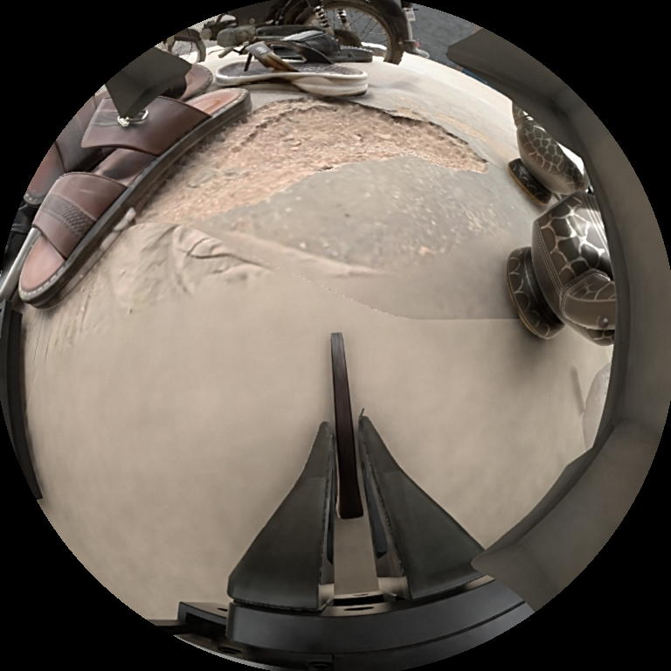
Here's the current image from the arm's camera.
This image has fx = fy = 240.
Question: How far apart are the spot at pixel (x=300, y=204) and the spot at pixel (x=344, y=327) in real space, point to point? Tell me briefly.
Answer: Straight line: 0.085 metres.

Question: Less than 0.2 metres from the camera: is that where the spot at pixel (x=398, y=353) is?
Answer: yes

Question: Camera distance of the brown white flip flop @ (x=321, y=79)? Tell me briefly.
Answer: Looks like 0.156 metres.

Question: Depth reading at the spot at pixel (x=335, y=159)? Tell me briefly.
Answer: Around 0.157 metres.

